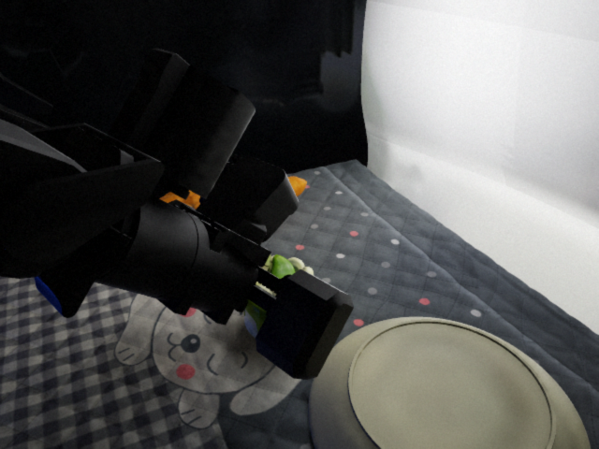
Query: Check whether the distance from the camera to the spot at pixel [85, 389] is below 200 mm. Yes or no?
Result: no
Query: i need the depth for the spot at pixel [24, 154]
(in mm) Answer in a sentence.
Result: From where the picture was taken, the spot at pixel [24, 154] is about 189 mm away.
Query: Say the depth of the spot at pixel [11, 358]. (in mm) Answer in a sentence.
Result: The picture puts the spot at pixel [11, 358] at a depth of 402 mm.
